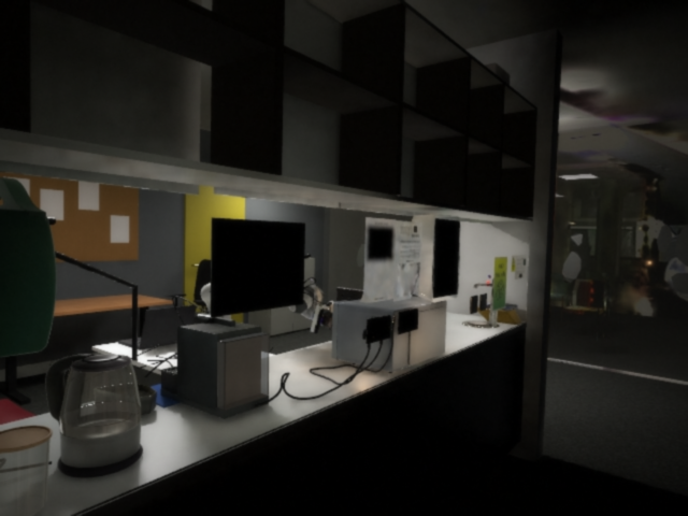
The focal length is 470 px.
Looking at this photo, is the dark grey box @ (234, 361) farther from the camera than the small black box @ (406, 323)?
[1] Yes
[2] No
2
closer one? the glass jug @ (106, 426) / the spot at (144, 417)
[1] the spot at (144, 417)
[2] the glass jug @ (106, 426)
2
the spot at (360, 416) further than 1 m from cam
[1] No
[2] Yes
2
Given the spot at (224, 310) and the tub lid @ (36, 433), return the one farther from the camera.
[1] the spot at (224, 310)
[2] the tub lid @ (36, 433)
1
Range to the spot at (244, 417)?
[1] 1.34 m
[2] 0.76 m
[3] 2.38 m
1
What's the camera depth reading for the spot at (57, 416)?
[1] 1.56 m
[2] 1.08 m
2
what is distance between the small black box @ (406, 323) and the dark grey box @ (234, 361)
[1] 0.44 m
[2] 0.72 m
[3] 1.18 m
[4] 1.93 m
2
What's the distance to the spot at (529, 261) from the camera position?
[1] 3.04 m
[2] 5.00 m
1
